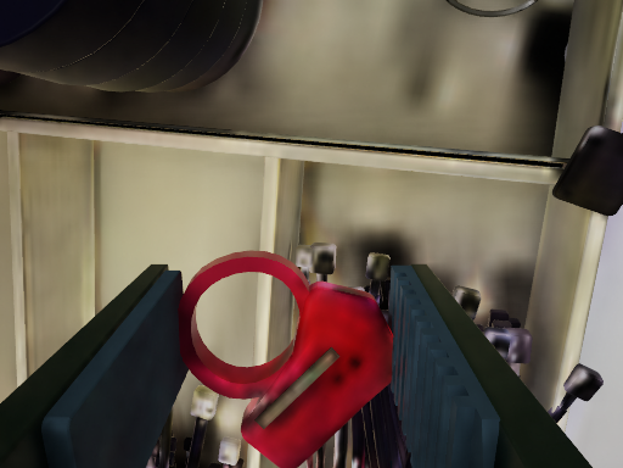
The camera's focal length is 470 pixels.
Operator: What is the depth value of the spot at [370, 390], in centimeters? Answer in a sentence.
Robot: The range from the camera to the spot at [370, 390] is 9.3 cm.
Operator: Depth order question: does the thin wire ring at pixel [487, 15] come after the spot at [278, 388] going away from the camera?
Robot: Yep
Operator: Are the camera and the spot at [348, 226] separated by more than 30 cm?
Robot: Nope
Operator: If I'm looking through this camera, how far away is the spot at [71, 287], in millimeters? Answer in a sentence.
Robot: The spot at [71, 287] has a depth from the camera of 203 mm.
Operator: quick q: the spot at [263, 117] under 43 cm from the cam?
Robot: Yep
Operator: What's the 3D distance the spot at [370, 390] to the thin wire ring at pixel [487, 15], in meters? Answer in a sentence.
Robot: The distance from the spot at [370, 390] to the thin wire ring at pixel [487, 15] is 0.140 m.
